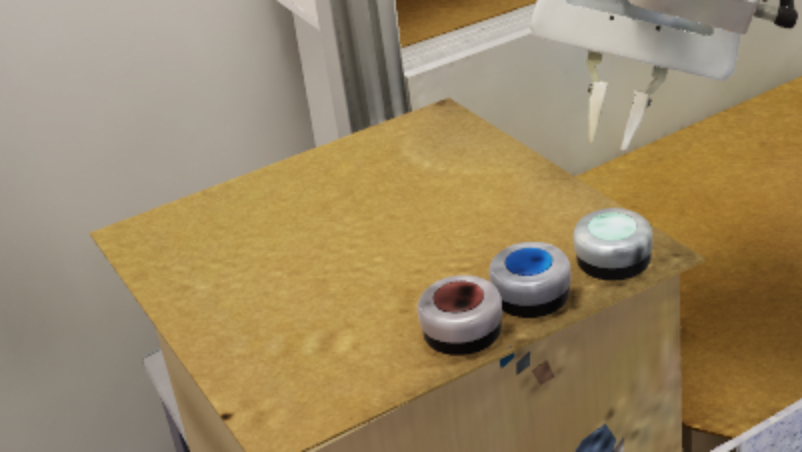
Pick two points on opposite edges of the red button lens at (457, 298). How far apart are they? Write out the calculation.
Physical size ≈ 4.2 cm
Edge pixels: (434, 298), (483, 298)
Size in pixels = 483 - 434 = 49 px
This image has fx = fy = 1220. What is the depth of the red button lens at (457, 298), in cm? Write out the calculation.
Distance = focal length · physical size / size in pixels = 1220 · 4.2 / 49 = 104.6 cm
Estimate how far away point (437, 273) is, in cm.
114.7
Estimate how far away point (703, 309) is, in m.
1.399
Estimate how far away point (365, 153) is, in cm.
135.5
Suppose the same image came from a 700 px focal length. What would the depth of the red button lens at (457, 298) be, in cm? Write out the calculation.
Distance = focal length · physical size / size in pixels = 700 · 4.2 / 49 = 60.0 cm
